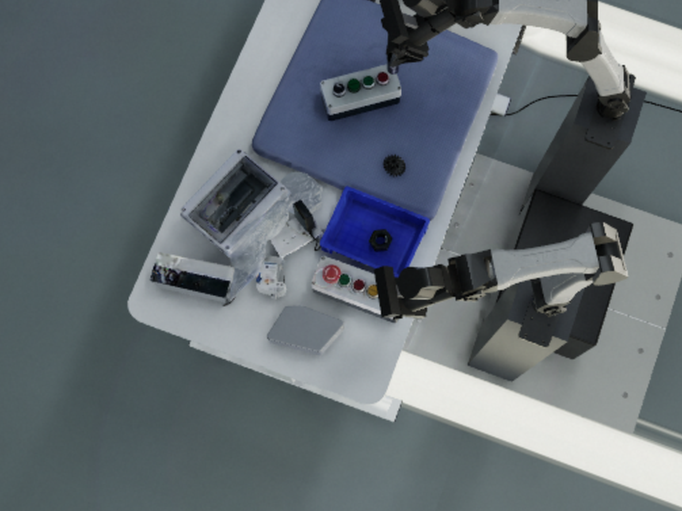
Compare the depth of point (524,82) and the button box near (355,91). Which is farther? point (524,82)
Say the depth of point (491,476). Give it in feet. Leave out the unit. 8.5
How far does the camera sit from the blue plastic bin near (343,232)? Give it in feet. Leave out the unit. 6.7
Next: depth of point (54,309) minus depth of the grey distribution box near (218,214). Give it in feet. Leave out the unit. 2.6
Is distance camera to point (627,414) smaller than 11 ft? True or false? True
For point (341,216) and point (677,235), whose distance to the camera is larger? point (677,235)
